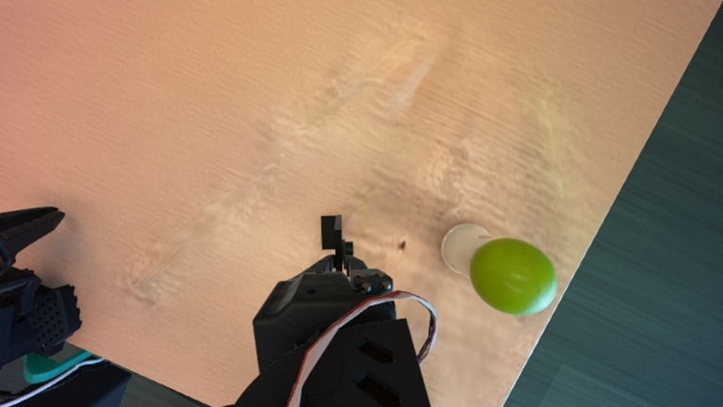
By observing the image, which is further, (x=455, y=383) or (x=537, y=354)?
(x=537, y=354)

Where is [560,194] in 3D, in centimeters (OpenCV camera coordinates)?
(23.5, -1.1, 27.6)

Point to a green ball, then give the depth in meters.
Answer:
(522,288), 0.168 meters

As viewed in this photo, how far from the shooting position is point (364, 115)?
0.274 metres

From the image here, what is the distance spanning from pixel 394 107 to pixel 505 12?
16.0 centimetres

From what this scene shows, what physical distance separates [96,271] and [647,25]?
712 millimetres

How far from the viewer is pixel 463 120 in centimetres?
27.2

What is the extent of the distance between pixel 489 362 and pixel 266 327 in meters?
0.310

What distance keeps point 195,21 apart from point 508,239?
15.88 inches

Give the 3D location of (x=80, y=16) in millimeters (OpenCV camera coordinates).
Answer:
(-329, -219, 274)

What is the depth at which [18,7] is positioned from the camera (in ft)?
0.901

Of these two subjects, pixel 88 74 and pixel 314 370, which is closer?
pixel 314 370

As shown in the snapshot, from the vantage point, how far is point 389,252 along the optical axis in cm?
28.5

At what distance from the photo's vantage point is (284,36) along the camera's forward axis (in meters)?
0.270

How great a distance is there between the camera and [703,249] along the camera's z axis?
1000mm

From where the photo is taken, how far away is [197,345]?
0.979 feet

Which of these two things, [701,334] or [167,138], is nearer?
[167,138]

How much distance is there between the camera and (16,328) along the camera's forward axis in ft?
0.890
